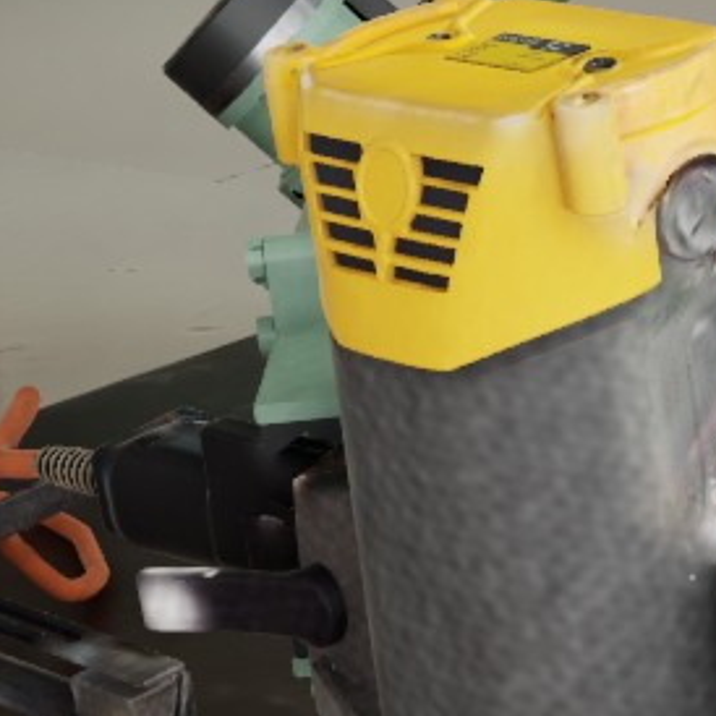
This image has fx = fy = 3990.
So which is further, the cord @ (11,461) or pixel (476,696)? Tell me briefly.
I think the cord @ (11,461).
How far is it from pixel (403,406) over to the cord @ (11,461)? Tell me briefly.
I get 0.25 meters.
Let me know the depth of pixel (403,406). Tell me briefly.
Looks like 0.83 meters.
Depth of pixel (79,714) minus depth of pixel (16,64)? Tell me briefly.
-1.32 meters, approximately.
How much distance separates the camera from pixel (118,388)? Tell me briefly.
Roughly 1.60 meters from the viewpoint.
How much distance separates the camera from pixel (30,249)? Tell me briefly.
It's 1.93 meters away.
